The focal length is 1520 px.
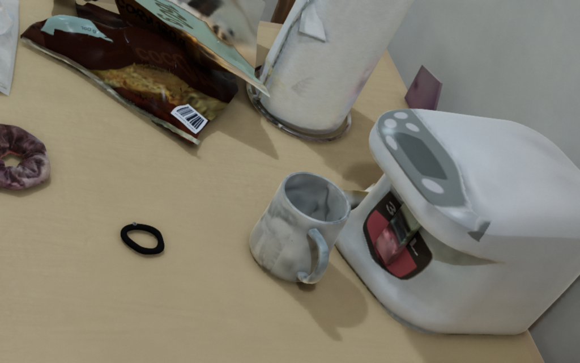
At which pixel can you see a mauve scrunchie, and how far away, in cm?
(37, 163), 185.7 cm

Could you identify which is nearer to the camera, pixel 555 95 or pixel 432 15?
pixel 555 95

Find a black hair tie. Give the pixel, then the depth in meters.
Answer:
(132, 244), 1.825 meters

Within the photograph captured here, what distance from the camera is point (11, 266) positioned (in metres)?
1.730

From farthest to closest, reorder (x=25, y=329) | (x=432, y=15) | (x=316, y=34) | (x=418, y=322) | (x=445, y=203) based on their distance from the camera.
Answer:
(x=432, y=15)
(x=316, y=34)
(x=418, y=322)
(x=445, y=203)
(x=25, y=329)

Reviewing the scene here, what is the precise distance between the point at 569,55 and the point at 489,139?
0.842 ft

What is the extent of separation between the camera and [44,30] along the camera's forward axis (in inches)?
80.54

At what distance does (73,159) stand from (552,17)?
68.3cm

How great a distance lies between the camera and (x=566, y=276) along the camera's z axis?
1902mm

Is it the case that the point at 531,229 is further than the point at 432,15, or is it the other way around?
the point at 432,15

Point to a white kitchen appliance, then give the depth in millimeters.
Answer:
[450, 216], 1773 millimeters

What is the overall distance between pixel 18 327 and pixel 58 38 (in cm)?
51.7

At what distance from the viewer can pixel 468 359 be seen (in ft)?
6.293

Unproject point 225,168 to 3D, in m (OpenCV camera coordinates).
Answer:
(-0.085, -0.017, 2.017)

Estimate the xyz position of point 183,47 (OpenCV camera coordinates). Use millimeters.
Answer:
(-144, -180, 2054)

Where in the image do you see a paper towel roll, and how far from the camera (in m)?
[337,64], 2.060 m

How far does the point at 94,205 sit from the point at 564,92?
0.651 metres

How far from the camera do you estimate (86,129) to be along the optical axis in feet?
6.452

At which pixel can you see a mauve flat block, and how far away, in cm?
(430, 85), 224.9 cm

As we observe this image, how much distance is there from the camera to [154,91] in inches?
79.85

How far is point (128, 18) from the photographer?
2.092 m

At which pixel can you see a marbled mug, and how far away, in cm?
[300,199], 193.2 cm

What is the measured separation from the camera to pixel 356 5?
78.57 inches
